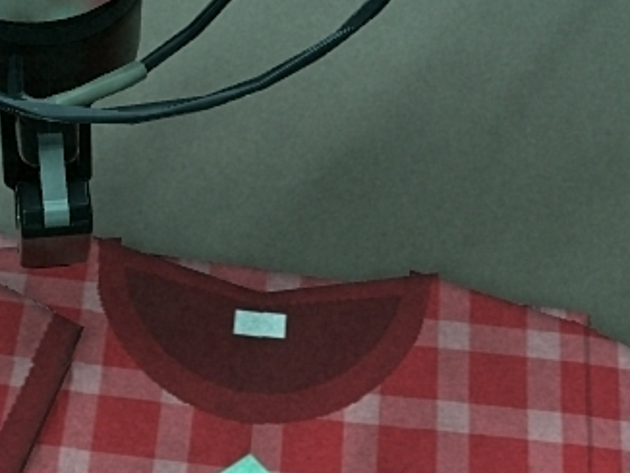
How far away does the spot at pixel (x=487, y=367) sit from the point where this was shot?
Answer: The spot at pixel (x=487, y=367) sits about 91.8 cm away.
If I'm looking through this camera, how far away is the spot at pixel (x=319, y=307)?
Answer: Looks like 92.4 cm.
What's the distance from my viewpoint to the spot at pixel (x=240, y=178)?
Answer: I'd estimate 96.5 cm.
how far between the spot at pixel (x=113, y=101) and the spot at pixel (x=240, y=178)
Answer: It's about 7.2 cm.
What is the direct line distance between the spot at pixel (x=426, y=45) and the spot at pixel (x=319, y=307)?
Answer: Estimated: 16.5 cm.
